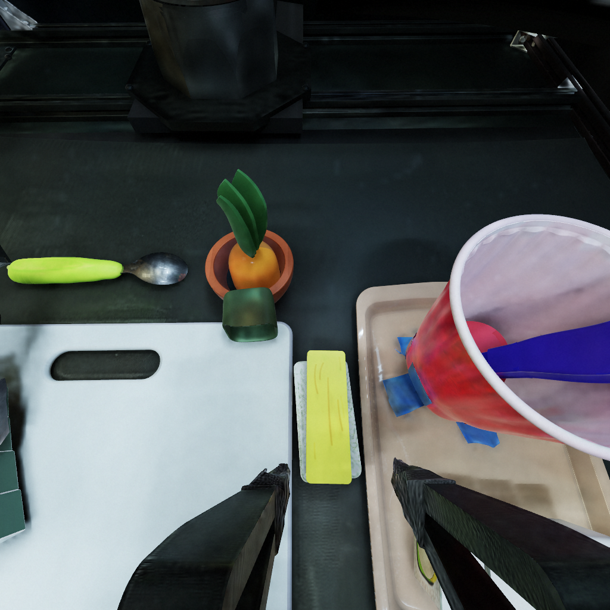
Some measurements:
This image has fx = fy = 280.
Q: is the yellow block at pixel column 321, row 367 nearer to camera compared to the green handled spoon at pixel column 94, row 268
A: yes
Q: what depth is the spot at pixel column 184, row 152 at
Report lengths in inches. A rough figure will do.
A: 12 inches
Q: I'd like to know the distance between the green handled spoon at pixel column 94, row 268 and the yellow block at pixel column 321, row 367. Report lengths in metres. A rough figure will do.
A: 0.20 metres
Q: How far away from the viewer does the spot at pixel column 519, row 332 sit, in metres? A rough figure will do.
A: 0.18 metres
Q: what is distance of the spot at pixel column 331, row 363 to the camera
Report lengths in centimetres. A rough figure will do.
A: 18 centimetres
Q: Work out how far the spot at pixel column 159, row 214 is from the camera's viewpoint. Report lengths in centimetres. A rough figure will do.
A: 27 centimetres
